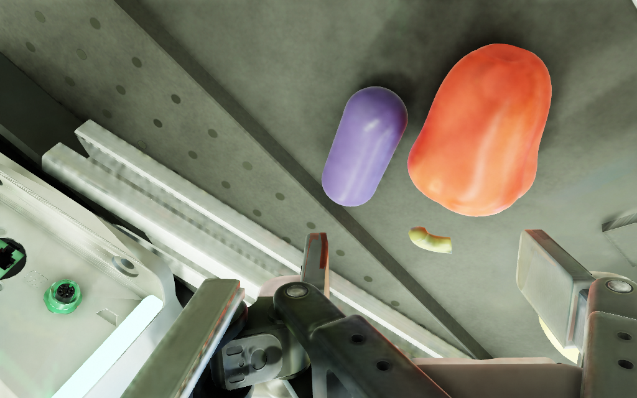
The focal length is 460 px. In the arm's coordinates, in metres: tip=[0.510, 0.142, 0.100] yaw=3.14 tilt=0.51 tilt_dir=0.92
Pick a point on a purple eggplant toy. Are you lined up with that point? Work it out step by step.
Purple eggplant toy: at (349, 169)
Where the gripper would land: (431, 193)
Offset right in the image: about -0.039 m
Offset up in the image: about -0.007 m, after correcting for the viewing angle (in raw pixels, the point is above the landing spot)
Image right, in the arm's axes = (cos(yaw), sin(yaw)) = (cos(3.14), sin(3.14)) = (-1.000, 0.002)
Image up, in the arm's axes = (-sin(yaw), cos(yaw)) = (-0.002, -1.000)
Move = offset right * image right + offset up * image up = -0.039 * (-1.000, 0.002) + (-0.007) * (-0.002, -1.000) = (0.039, 0.007) m
New position = tip + move = (0.510, 0.142) + (0.039, 0.007) = (0.549, 0.149) m
Distance to move = sqrt(0.039^2 + 0.007^2) = 0.040 m
Lined up (within 0.02 m)? 0.040 >= 0.02, so no
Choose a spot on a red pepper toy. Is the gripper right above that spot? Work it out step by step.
Red pepper toy: at (500, 134)
Where the gripper would land: (431, 193)
Offset right in the image: about 0.021 m
Offset up in the image: about 0.031 m
Image right, in the arm's axes = (cos(yaw), sin(yaw)) = (cos(3.14), sin(3.14)) = (-1.000, 0.002)
Image up, in the arm's axes = (-sin(yaw), cos(yaw)) = (-0.002, -1.000)
Move = offset right * image right + offset up * image up = 0.021 * (-1.000, 0.002) + 0.031 * (-0.002, -1.000) = (-0.021, -0.031) m
New position = tip + move = (0.510, 0.142) + (-0.021, -0.031) = (0.489, 0.111) m
Distance to move = sqrt((-0.021)^2 + (-0.031)^2) = 0.037 m
Lined up (within 0.02 m)? 0.037 >= 0.02, so no
